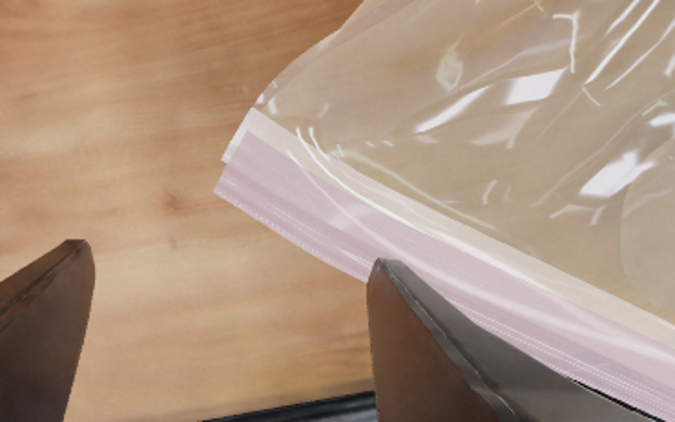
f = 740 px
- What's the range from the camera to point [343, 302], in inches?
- 10.6in.
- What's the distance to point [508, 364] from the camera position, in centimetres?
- 9.6cm.
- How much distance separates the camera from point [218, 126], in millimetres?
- 245mm.
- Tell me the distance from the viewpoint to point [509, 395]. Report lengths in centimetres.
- 8.6cm.
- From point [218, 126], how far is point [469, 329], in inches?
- 6.1in.
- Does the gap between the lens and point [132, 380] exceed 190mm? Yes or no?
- Yes.
